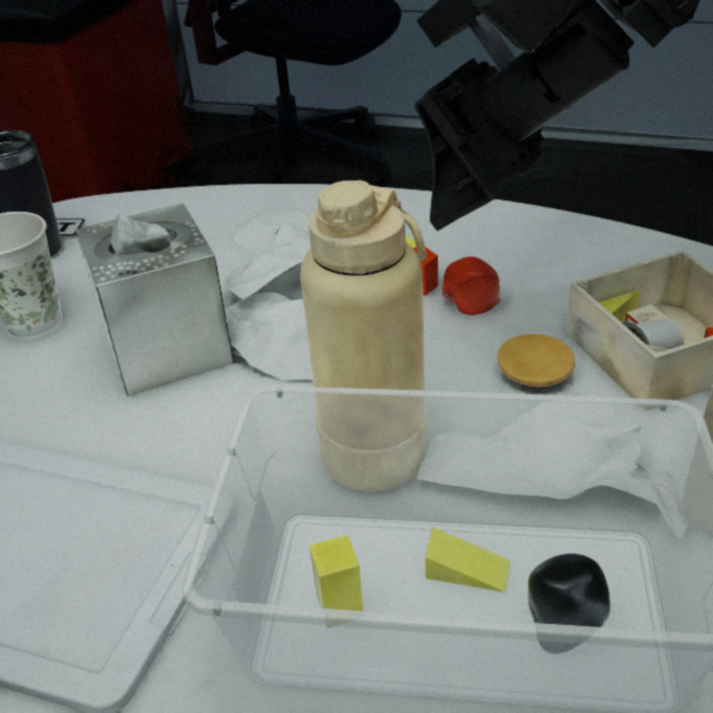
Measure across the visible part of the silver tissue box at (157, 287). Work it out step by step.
Physical span ≈ 16.9 cm
Opposite edges: (136, 214), (184, 378)
Apparent span = √((184 - 136)² + (378 - 214)²) = 171 px
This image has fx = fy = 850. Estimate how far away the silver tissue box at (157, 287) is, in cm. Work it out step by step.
Depth = focal length · physical span / apparent span = 850 · 16.9 / 171 = 84.0 cm
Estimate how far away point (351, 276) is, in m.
0.594
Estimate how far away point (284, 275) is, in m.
0.977
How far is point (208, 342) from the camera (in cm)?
83.3
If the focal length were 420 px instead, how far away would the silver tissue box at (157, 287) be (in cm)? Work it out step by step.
Depth = focal length · physical span / apparent span = 420 · 16.9 / 171 = 41.5 cm
